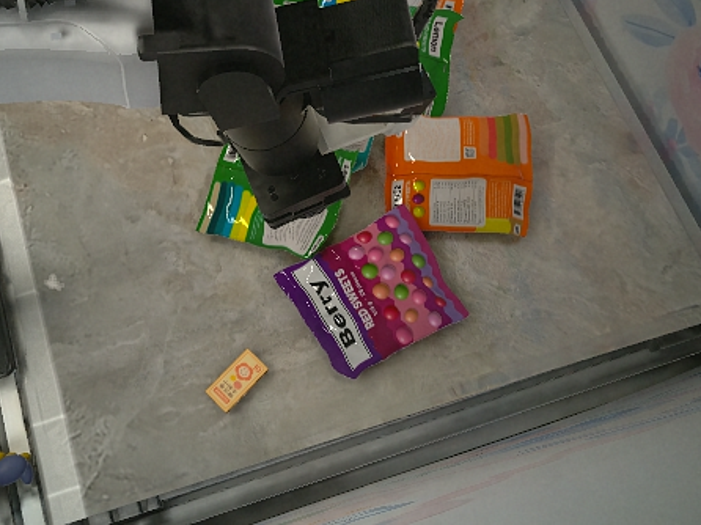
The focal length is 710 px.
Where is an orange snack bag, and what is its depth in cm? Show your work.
Pixel: (477, 183)
Opposite edges: (386, 175), (532, 175)
Apparent size = 532 - 386 = 146 px
Real size: about 15.3 cm
Depth = focal length * real size / apparent size = 710 * 15.3 / 146 = 74.4 cm
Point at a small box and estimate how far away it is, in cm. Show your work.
Pixel: (227, 389)
Opposite edges: (216, 402), (259, 359)
Apparent size = sqrt((259 - 216)^2 + (402 - 359)^2) = 61 px
Real size: about 6.1 cm
Depth = focal length * real size / apparent size = 710 * 6.1 / 61 = 71.0 cm
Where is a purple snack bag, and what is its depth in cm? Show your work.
Pixel: (340, 285)
Opposite edges: (309, 329), (436, 259)
Apparent size = sqrt((436 - 309)^2 + (329 - 259)^2) = 145 px
Real size: about 14.9 cm
Depth = focal length * real size / apparent size = 710 * 14.9 / 145 = 73.0 cm
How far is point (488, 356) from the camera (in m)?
0.718
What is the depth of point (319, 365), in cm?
72.5
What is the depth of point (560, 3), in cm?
84.5
